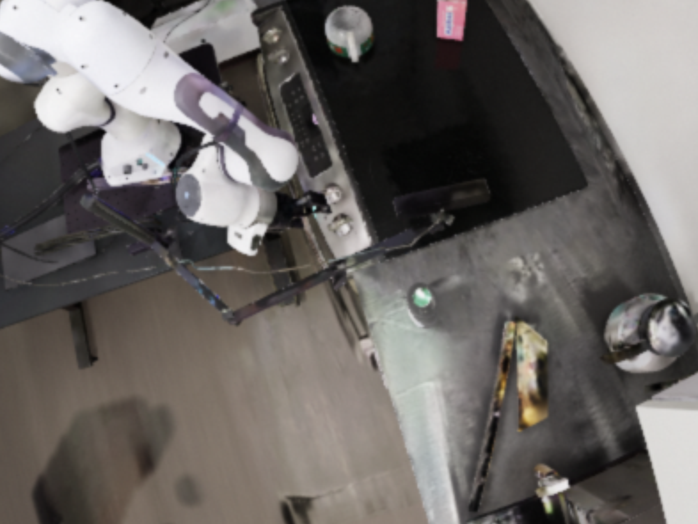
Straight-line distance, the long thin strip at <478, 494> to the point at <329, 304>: 117.9 cm.
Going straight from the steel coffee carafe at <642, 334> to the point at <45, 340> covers 236.4 cm.
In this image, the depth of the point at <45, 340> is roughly 219.0 cm.
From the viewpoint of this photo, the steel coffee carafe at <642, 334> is 94.0 cm away.
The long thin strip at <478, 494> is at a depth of 101.2 cm.
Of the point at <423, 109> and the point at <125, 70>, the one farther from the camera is the point at <423, 109>.
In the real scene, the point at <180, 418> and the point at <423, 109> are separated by 156.4 cm, point to point.
